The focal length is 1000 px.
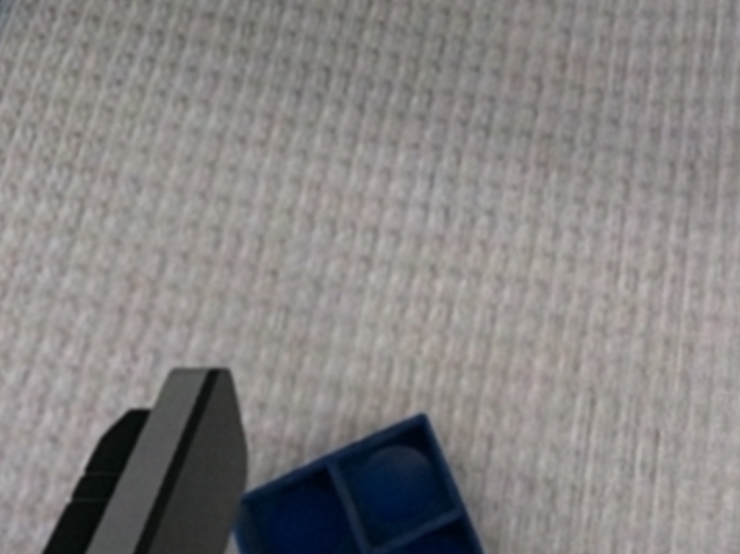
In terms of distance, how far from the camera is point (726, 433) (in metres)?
0.361

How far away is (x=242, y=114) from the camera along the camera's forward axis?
15.33 inches

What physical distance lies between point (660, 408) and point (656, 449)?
0.015 metres

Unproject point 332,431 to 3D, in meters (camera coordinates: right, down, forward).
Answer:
(-0.012, 0.054, 0.367)

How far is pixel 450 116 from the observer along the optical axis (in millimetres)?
388

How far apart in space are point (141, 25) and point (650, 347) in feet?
0.753

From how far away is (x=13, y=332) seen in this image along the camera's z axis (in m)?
0.374

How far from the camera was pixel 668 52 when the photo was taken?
390 mm

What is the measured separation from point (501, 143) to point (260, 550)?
168mm

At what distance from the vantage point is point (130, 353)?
37.3 cm

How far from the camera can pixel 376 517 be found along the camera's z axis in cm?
34.0

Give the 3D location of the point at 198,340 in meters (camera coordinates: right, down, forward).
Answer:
(-0.059, 0.022, 0.374)

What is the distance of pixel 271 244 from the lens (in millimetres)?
380

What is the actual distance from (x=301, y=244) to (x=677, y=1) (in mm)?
183

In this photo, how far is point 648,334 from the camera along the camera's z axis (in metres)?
0.369

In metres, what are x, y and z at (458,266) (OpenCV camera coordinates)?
(0.033, -0.004, 0.376)
